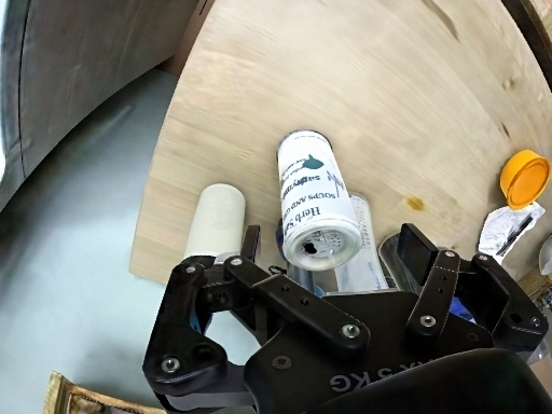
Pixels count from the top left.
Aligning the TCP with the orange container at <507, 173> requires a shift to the right.
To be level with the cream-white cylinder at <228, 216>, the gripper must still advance sixty millimetres.
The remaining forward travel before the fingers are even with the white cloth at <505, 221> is one hundred thirty-eight millimetres.
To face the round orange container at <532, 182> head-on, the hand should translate two hundred eighty-two millimetres right and twenty millimetres up.
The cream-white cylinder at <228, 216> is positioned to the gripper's left.
